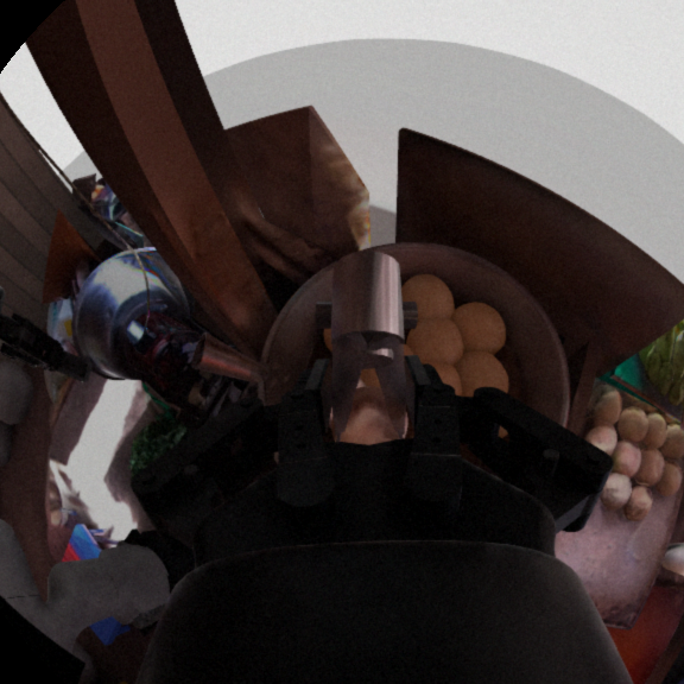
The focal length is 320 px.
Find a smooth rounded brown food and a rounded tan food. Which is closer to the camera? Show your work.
Smooth rounded brown food: pixel (436, 331), depth ≈ 40.1 cm
Rounded tan food: pixel (606, 396), depth ≈ 47.6 cm
Comparison: 40.1 < 47.6
Answer: smooth rounded brown food
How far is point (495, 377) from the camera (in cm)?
37.7
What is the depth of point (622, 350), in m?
0.41
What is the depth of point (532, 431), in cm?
8.6
